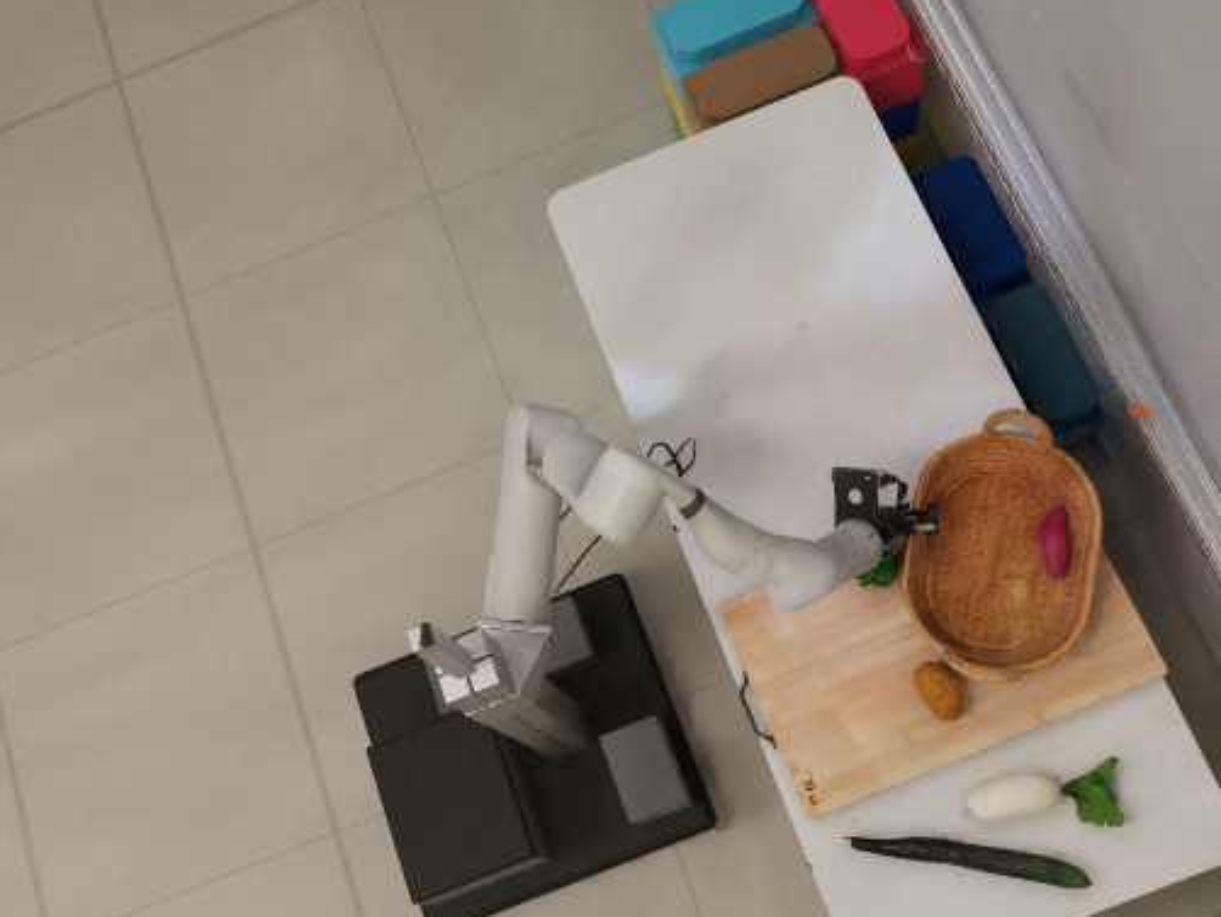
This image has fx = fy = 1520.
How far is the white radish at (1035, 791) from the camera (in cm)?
215.0
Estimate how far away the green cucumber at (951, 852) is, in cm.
209.6
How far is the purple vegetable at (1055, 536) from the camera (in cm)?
230.2
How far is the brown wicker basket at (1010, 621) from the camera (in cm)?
226.6
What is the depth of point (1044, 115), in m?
2.506
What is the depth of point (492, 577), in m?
2.173
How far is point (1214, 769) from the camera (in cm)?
271.3
